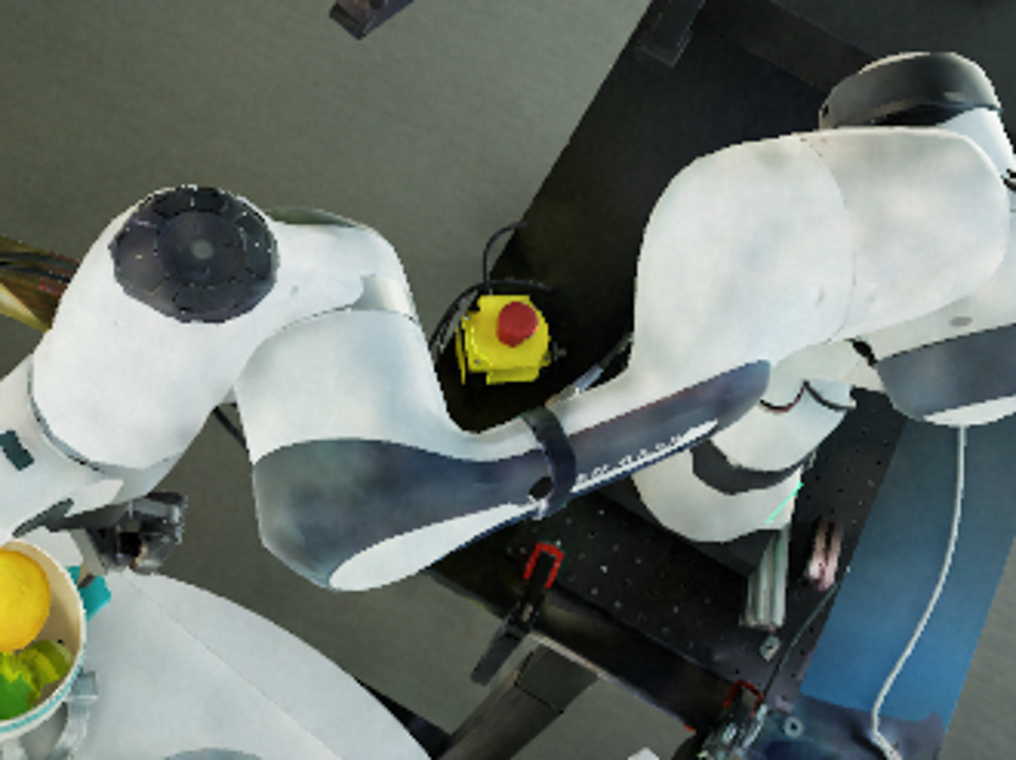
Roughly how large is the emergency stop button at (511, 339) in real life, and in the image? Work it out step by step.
Real span ≈ 9.0 cm
Opposite edges: (456, 343), (547, 337)
Span in the image = √((547 − 456)² + (343 − 337)²) = 91 px
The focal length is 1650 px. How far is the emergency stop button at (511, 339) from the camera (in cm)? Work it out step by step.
Distance from the camera = focal length × real span / span in the image = 1650 × 9.0 / 91 = 163.2 cm
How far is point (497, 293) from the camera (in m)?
1.685
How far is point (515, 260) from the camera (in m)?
1.707
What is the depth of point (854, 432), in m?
1.680
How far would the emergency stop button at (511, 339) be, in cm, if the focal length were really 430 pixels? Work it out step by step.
Distance from the camera = focal length × real span / span in the image = 430 × 9.0 / 91 = 42.5 cm
